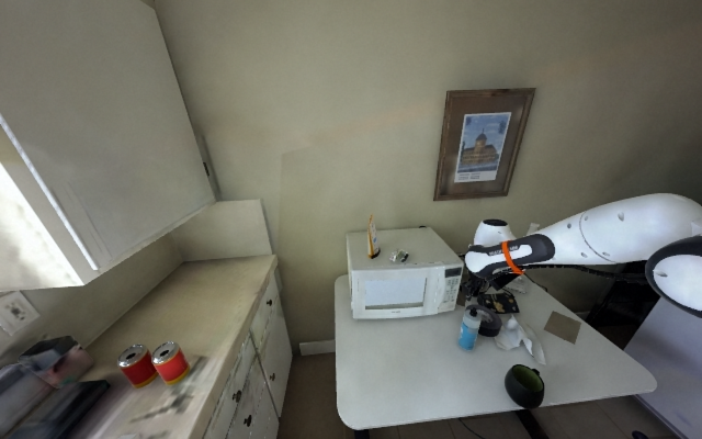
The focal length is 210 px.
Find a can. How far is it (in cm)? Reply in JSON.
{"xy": [127, 362], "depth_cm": 60.4}
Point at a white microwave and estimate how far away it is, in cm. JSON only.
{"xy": [427, 269], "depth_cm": 96.0}
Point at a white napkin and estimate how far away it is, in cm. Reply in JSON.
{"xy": [505, 336], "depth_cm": 96.8}
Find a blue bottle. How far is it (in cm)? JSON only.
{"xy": [468, 322], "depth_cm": 86.0}
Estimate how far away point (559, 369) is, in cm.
83.3
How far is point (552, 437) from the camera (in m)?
1.20
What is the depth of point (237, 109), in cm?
99.9
